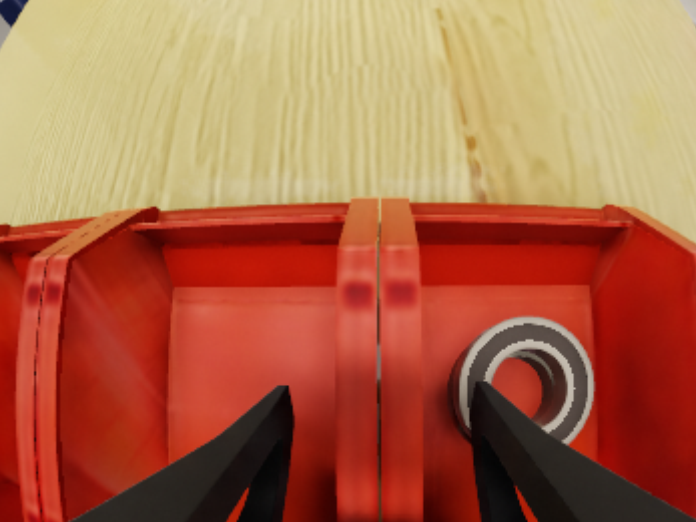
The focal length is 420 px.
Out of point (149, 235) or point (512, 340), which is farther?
point (149, 235)

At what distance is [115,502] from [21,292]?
212mm

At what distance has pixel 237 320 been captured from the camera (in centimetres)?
17.9

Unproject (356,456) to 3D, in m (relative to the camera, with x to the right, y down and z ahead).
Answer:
(0.001, 0.047, 0.093)

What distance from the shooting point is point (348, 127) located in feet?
0.670

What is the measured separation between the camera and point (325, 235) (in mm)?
163

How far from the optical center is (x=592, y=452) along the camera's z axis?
0.484 ft

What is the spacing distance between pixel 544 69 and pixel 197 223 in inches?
8.09

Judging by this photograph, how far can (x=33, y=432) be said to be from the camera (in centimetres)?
10.0

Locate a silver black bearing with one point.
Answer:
[576, 394]

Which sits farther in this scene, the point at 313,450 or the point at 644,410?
the point at 313,450

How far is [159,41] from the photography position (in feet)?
0.786

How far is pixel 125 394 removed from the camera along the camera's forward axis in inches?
5.53

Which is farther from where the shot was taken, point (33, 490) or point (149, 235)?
point (149, 235)

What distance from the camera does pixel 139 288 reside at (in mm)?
157

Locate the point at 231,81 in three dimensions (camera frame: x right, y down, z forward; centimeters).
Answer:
(-6.9, -10.4, 22.1)

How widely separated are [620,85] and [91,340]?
0.987ft

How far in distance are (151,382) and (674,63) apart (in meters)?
0.372
